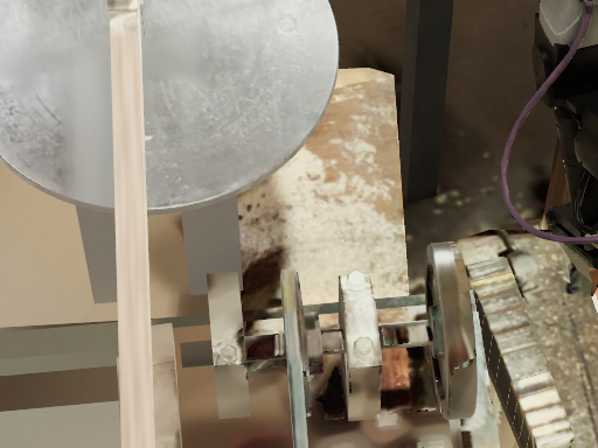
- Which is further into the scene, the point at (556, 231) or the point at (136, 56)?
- the point at (556, 231)
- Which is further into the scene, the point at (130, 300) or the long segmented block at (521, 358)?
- the long segmented block at (521, 358)
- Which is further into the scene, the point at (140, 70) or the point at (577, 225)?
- the point at (577, 225)
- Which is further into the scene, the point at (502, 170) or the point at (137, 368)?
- the point at (502, 170)
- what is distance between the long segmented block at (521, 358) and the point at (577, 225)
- about 0.5 ft
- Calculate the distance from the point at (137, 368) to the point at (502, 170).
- about 1.8 ft
